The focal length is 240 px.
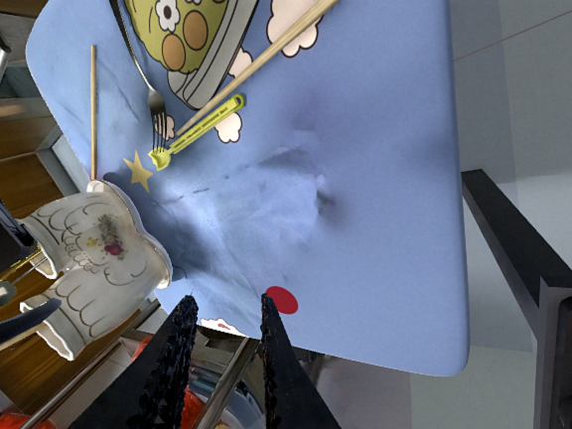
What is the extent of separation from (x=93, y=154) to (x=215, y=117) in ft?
0.75

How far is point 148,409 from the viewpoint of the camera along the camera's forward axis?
6.0 centimetres

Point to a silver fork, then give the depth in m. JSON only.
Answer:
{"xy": [155, 98], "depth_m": 0.229}

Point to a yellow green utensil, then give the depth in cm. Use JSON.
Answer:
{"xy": [232, 103], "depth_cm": 19.7}

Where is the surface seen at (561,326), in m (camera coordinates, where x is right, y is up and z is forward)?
(0.179, -0.075, 0.189)

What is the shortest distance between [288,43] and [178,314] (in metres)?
0.18

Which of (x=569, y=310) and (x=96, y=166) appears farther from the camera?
(x=96, y=166)

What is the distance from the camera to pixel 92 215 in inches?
10.42

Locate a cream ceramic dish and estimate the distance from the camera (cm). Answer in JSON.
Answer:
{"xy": [124, 198], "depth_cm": 30.2}

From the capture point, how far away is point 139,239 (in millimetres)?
322

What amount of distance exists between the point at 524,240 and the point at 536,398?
200mm

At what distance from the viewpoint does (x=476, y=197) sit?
50.4 centimetres

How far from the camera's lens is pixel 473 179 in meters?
0.58

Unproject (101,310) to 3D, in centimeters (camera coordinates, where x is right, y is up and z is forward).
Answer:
(-21.7, -11.1, 24.4)

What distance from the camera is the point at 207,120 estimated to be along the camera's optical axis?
0.21 metres

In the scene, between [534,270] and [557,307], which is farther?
[534,270]

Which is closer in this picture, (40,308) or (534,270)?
(40,308)

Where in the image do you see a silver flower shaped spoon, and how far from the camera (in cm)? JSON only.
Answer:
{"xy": [1, 296], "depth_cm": 24.2}

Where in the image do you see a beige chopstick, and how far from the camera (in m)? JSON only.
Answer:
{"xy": [298, 27], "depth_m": 0.159}

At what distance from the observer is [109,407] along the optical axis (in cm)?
5.3

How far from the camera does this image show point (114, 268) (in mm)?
269

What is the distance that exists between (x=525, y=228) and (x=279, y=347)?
1.464ft
